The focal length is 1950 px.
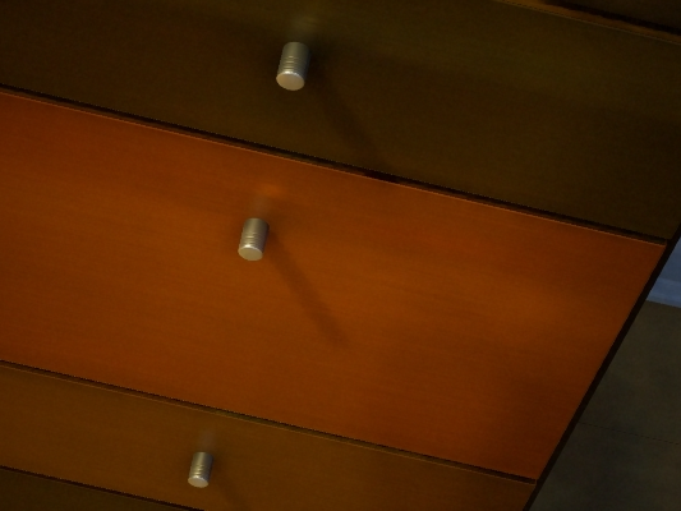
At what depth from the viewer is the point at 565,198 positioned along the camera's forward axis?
2.702 ft

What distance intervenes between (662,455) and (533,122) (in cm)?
75.8

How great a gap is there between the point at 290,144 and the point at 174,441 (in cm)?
27.8

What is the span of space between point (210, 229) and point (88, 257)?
7.0cm

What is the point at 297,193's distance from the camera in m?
0.850

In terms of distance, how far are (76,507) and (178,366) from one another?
186 millimetres

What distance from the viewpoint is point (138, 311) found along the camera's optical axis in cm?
95.0

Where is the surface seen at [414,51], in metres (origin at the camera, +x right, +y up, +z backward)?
(0.029, 0.080, -0.762)

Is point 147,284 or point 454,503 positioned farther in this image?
point 454,503

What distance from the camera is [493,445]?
1.002m

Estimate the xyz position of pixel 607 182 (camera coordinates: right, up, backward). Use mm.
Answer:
(111, 31, -810)

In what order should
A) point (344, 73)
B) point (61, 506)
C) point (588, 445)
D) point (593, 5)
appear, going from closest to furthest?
point (593, 5) → point (344, 73) → point (61, 506) → point (588, 445)

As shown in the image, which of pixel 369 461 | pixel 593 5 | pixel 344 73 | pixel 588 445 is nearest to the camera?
pixel 593 5

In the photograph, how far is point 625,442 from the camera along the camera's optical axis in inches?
58.88

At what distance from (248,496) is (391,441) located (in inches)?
4.48

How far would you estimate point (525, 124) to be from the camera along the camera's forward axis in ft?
2.584

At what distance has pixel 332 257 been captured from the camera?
2.906 ft

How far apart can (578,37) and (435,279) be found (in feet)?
0.592

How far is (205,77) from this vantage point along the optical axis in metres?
0.796

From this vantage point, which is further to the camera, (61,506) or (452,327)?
(61,506)

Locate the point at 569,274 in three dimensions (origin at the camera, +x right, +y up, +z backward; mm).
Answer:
(102, -8, -867)

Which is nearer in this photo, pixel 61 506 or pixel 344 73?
pixel 344 73

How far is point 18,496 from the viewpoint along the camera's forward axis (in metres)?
1.133
